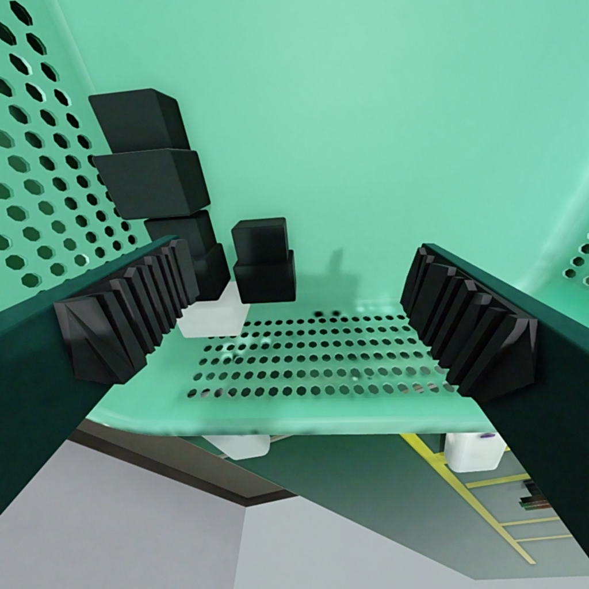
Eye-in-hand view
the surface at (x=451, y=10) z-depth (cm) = 11.1
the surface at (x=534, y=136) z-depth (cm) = 13.8
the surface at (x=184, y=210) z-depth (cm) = 13.2
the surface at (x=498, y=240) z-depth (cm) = 17.5
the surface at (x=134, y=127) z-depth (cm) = 12.0
